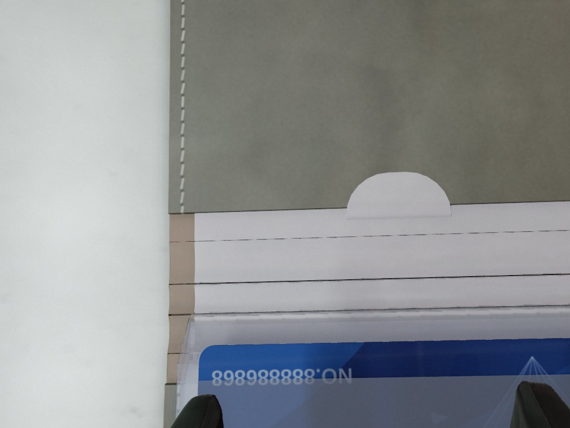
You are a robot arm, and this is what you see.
1. How far does the TCP still need to travel forward to reach the level of the point at (57, 167) (millimeters)? Return JSON.
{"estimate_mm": 67}
2. aligned with the point at (57, 167) within 30 millimetres? Return JSON.
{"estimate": false}
3. Left/right offset of the blue card at (302, 355) with respect to the end effector (millimeters)? Return JSON. Positive means right.
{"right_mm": -10}
4. Report the distance the blue card at (302, 355) lies ahead of the fingertips along the gripper's heading. Answer in millimeters. Return JSON.
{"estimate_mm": 26}
5. How close are the fingertips to the point at (192, 59), distance-wise (millimeters)? Return JSON.
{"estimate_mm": 88}
